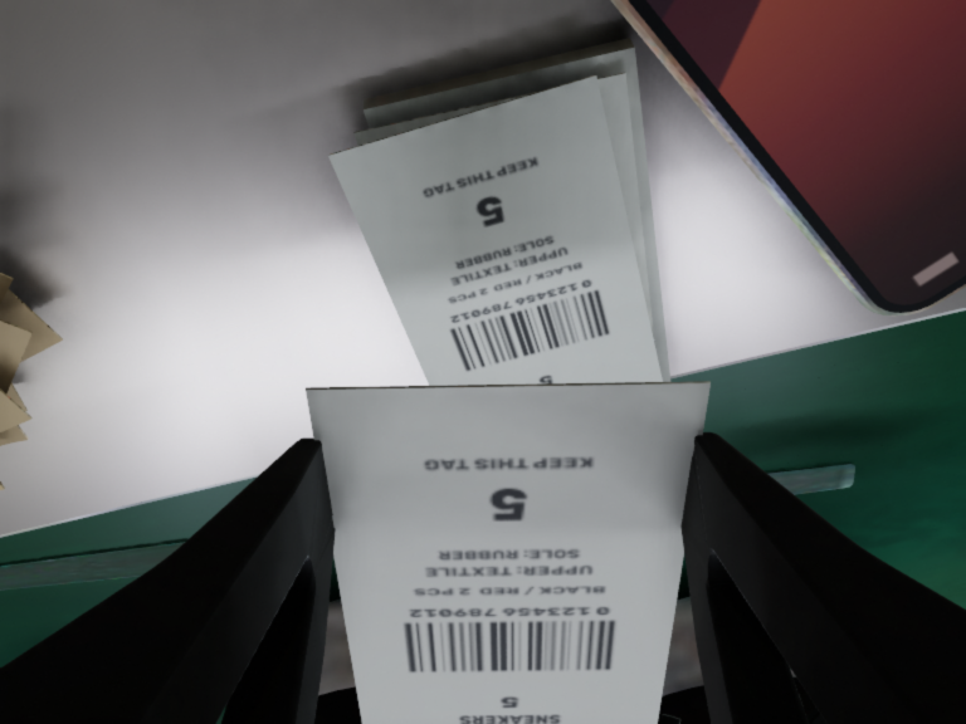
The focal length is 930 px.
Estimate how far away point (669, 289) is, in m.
0.19
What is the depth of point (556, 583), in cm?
12.5
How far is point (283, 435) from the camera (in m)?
0.21
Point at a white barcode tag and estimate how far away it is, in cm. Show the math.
Position in the image: (476, 262)
Endpoints: (383, 281), (629, 227)
Apparent span = √((629 - 383)² + (281 - 227)²) = 252 px
True span ≈ 4.6 cm
Depth = focal length × true span / apparent span = 930 × 4.6 / 252 = 17.0 cm
